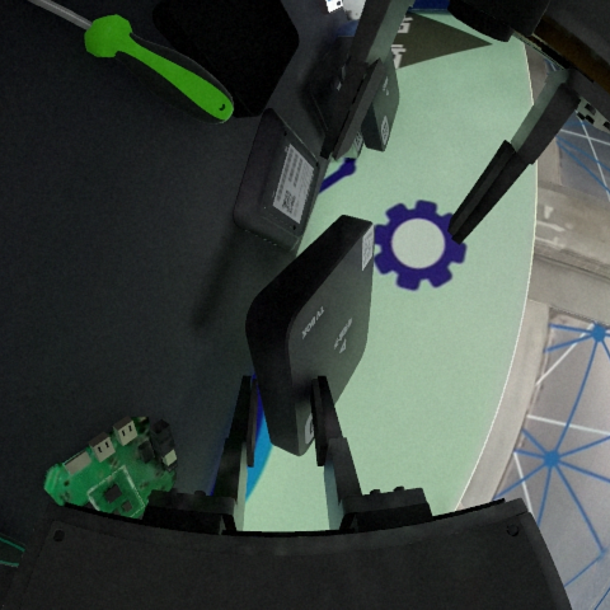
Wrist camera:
Would the screwdriver near [148, 64] remain out ahead of the end effector after it moves 60 millimetres forward? Reply YES or NO. -> NO.
In the picture from the camera on the wrist, what's the up/down difference between the screwdriver near [148, 64] and the gripper's direction line? I need it in mm. Answer in a sentence. -> In the wrist camera image, the vertical offset of the screwdriver near [148, 64] from the gripper's pointing line is 159 millimetres up.
The screwdriver near [148, 64] sits on which side of the fingers, left or right? Answer in a sentence. -> From the hand's current position, the screwdriver near [148, 64] is to the left.
